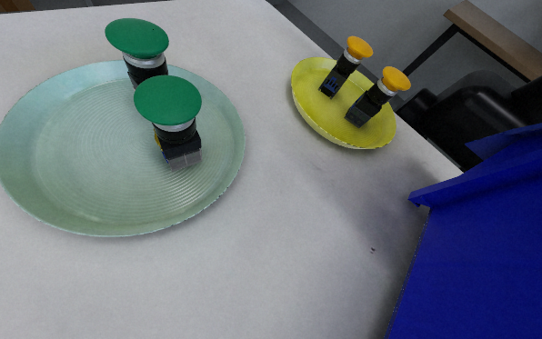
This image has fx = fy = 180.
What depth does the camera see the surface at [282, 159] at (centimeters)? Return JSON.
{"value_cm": 21.8}
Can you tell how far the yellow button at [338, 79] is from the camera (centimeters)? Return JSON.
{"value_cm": 27.1}
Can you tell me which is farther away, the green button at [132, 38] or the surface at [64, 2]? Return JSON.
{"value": "surface at [64, 2]"}
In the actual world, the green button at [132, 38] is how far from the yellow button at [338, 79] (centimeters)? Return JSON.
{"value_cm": 25.2}
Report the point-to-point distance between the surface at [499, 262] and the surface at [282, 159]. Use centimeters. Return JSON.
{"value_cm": 18.6}
